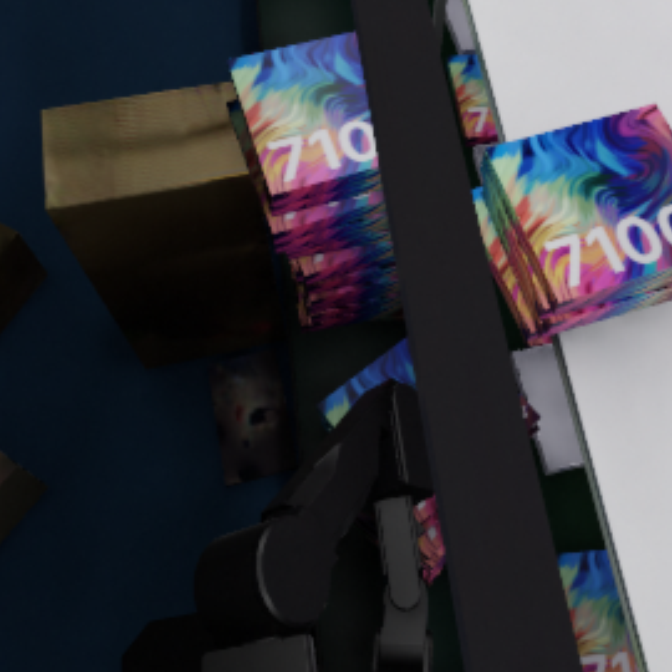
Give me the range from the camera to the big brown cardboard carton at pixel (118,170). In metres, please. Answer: 1.75 meters
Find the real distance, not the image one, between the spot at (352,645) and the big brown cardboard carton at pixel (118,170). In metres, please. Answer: 1.02 meters
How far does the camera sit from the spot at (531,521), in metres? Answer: 0.42 meters
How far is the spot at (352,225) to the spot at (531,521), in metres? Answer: 0.91 meters
